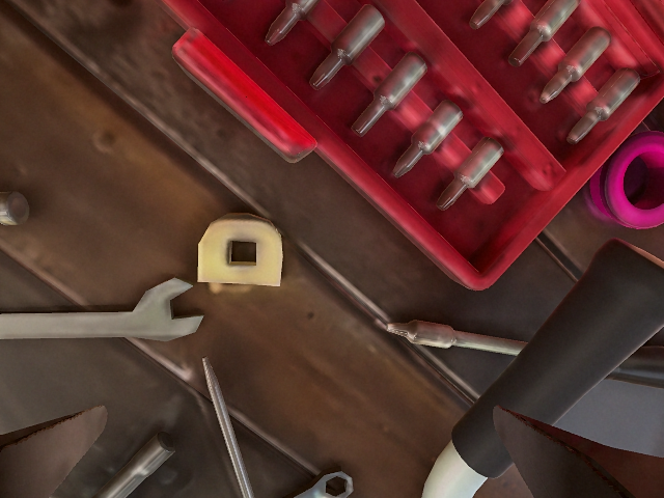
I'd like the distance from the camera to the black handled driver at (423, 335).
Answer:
18.4 centimetres
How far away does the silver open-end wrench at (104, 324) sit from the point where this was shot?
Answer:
17.2 centimetres
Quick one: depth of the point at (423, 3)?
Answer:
16.5 centimetres
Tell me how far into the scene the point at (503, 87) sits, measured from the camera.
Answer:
17.4 centimetres
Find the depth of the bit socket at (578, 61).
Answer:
16.6 centimetres
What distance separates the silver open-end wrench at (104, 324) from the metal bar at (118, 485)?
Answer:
6.8 centimetres
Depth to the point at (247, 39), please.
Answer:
15.9 centimetres
